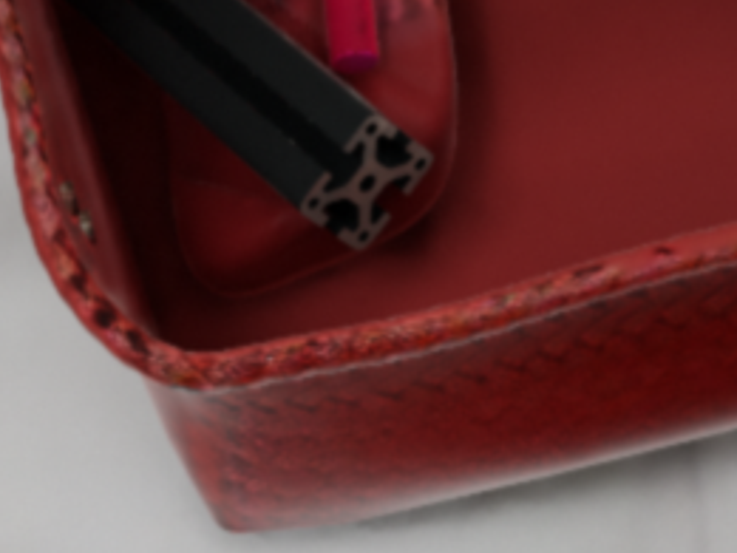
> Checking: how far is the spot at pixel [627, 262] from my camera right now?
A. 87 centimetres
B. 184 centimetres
A
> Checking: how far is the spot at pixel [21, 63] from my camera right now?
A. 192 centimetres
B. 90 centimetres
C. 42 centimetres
B
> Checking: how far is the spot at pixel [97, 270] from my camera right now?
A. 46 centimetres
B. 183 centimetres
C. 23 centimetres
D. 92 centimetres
D
